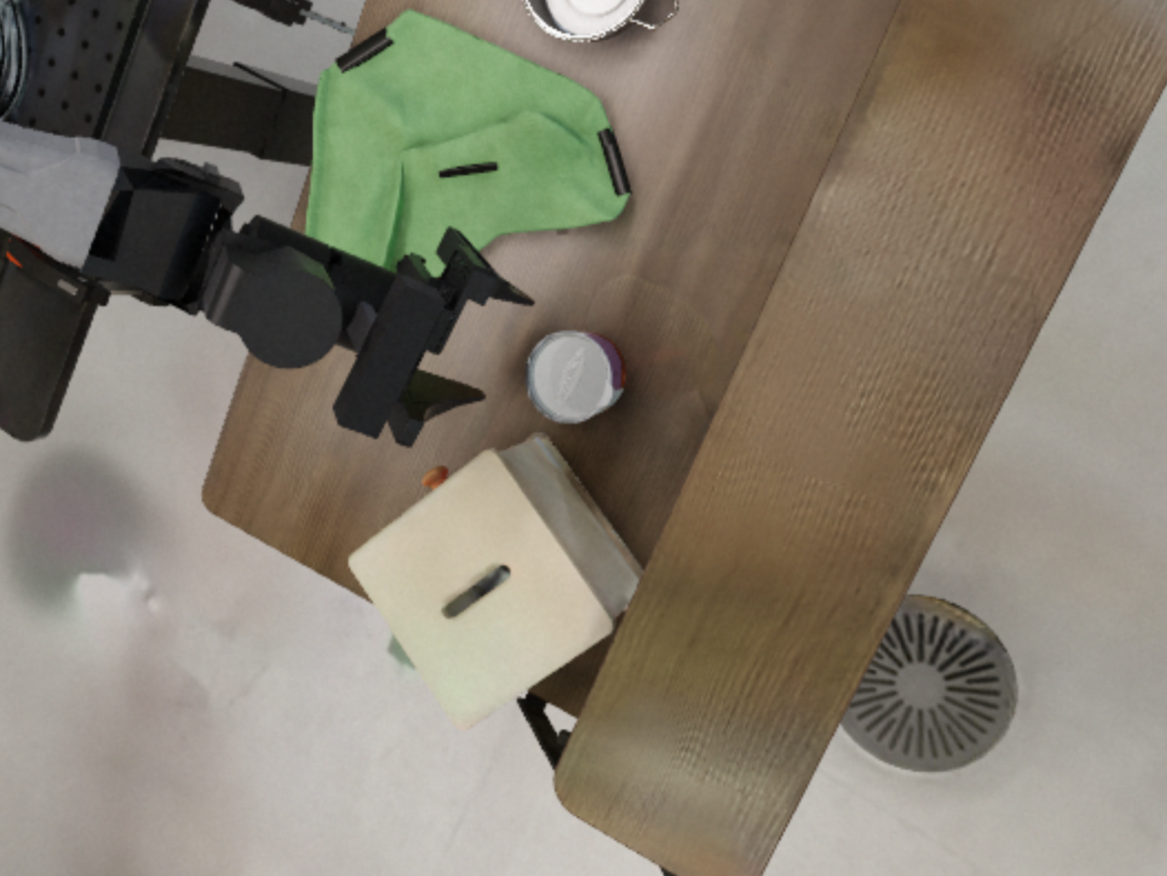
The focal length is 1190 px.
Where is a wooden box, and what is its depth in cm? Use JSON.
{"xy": [538, 544], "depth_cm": 80.5}
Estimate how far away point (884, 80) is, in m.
0.68
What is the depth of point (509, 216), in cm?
89.8
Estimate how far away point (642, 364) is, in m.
0.88
